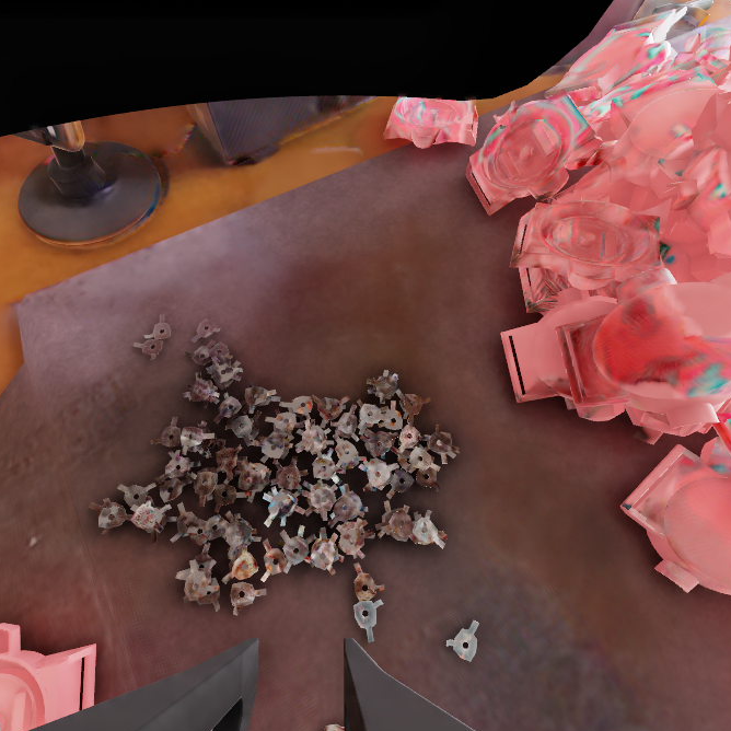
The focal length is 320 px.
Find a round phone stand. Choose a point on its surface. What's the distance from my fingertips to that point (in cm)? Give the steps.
Where the fingertips would meet: at (301, 660), depth ≈ 9.5 cm
Round phone stand: at (101, 172), depth ≈ 18.4 cm
Forward = object depth - fingertip depth = 18.4 - 9.5 = 8.9 cm
Right of the fingertips ≈ -12.7 cm
Down from the fingertips ≈ -20.7 cm
Total distance = sqrt(forward^2 + right^2 + down^2) = sqrt(8.9^2 + (-12.7)^2 + (-20.7)^2) = 25.9 cm
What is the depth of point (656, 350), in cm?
10.5
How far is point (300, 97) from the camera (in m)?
0.195
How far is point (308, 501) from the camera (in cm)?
13.4
